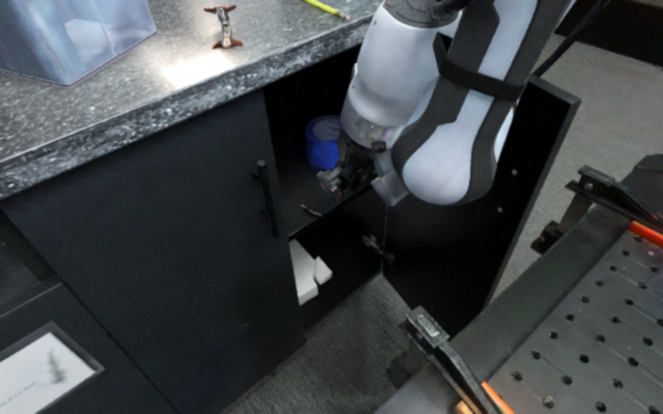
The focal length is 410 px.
Find the real distance, not the image one, between the yellow pencil at (336,13) and the surface at (565,88). Write numbers in words.
Answer:
One thousand eight hundred seventy millimetres.
Find the real distance, not the image one, between the surface at (311,15) and the surface at (355,390). Write numbers in words.
Answer:
Eight hundred eighty-three millimetres.
Find the real distance, not the image one, between the surface at (35,240) and the surface at (532,317). Write numbers in words.
Answer:
Five hundred one millimetres.
Find the real distance, not the image one, between the surface at (111,368) and the surface at (254,145). Write numbers in words.
Answer:
Four hundred three millimetres.
Estimate the distance between the camera and the surface at (355,390). Write numbers in words.
Answer:
One thousand fifty-six millimetres.
